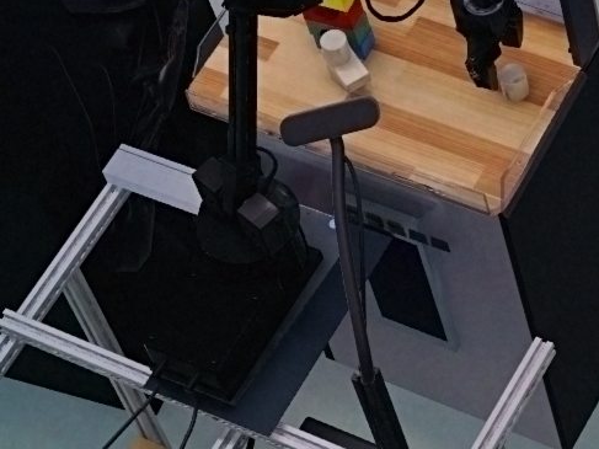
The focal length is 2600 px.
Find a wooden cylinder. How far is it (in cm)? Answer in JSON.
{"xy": [515, 71], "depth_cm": 275.0}
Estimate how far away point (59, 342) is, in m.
2.67
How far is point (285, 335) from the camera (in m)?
2.60
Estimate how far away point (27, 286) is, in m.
3.06
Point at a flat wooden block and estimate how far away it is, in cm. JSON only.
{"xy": [346, 75], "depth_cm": 276.5}
